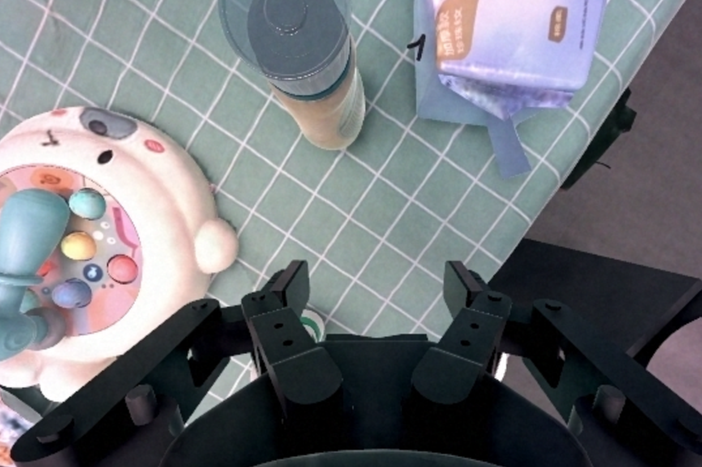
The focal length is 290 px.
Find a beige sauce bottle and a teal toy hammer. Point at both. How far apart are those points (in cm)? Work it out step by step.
Beige sauce bottle: pixel (320, 118), depth ≈ 17.4 cm
Teal toy hammer: pixel (3, 330), depth ≈ 19.8 cm
Offset across the image ≈ 25.7 cm
Depth offset = 19.8 - 17.4 = 2.4 cm
Distance = √(offset across the image² + depth offset²) = √(25.7² + 2.4²) = 25.8 cm
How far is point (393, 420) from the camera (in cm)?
6.1
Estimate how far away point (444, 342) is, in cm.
7.5
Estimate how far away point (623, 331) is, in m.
0.32
